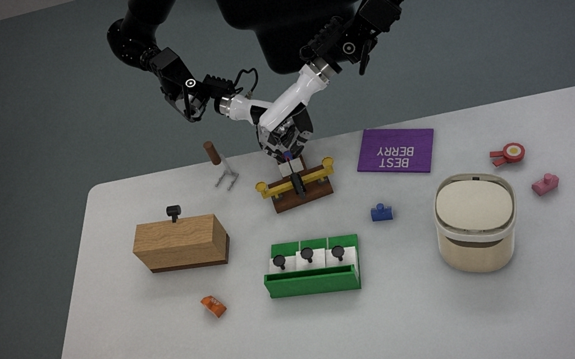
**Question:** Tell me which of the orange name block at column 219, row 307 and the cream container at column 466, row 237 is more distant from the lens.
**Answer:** The orange name block.

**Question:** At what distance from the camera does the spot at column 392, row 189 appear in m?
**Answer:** 1.198 m.

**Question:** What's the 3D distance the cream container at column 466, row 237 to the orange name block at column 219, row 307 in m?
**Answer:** 0.470 m.

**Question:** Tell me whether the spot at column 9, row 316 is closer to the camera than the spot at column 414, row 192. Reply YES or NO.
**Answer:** NO.

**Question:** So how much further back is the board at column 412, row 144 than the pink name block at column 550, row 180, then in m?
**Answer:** 0.165 m.

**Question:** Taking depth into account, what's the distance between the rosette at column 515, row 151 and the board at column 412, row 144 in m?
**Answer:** 0.204 m.

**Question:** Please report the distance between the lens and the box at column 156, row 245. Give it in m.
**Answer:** 1.144 m.

